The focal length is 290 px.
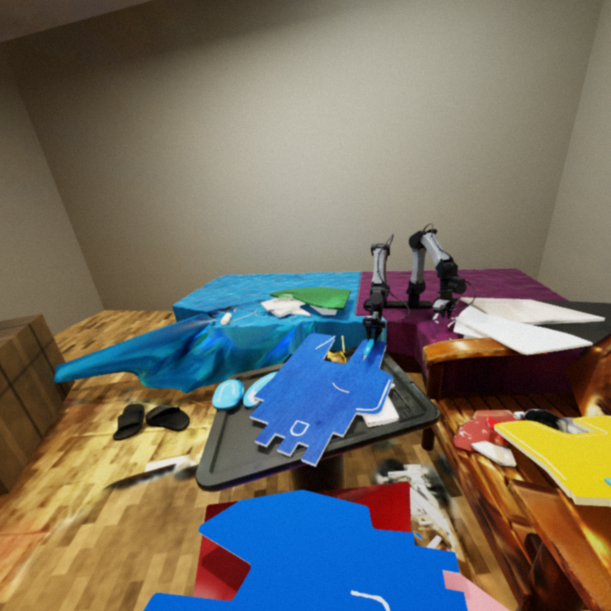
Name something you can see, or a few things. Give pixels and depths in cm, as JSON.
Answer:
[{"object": "blue foam cutout", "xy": [320, 411], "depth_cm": 100.6}, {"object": "yellow foam cutout", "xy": [600, 478], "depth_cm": 58.1}, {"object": "white wedge", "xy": [498, 453], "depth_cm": 94.9}, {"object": "large off-white sheet", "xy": [543, 313], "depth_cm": 141.3}]

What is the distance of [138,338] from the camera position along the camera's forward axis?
1.916 metres

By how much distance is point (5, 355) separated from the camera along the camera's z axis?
59.80 inches

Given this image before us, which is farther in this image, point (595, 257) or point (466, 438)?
point (595, 257)

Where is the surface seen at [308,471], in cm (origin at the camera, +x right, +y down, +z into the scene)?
(1.1, 57.6, 99.7)

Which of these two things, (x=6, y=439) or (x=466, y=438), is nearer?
(x=466, y=438)

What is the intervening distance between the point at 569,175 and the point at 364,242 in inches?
58.01

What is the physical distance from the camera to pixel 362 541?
67.7cm

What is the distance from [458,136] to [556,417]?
2.000 m

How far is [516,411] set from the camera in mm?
1131

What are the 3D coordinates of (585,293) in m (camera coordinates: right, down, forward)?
(1.792, -0.073, 1.849)

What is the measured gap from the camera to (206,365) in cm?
175.0

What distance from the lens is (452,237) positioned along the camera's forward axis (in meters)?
2.412

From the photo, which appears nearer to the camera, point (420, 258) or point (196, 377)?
point (420, 258)

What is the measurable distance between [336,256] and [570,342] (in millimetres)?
1845

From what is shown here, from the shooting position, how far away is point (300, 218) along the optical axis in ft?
8.615

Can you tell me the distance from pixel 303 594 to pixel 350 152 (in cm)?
255.0

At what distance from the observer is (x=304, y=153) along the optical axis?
241.2 centimetres
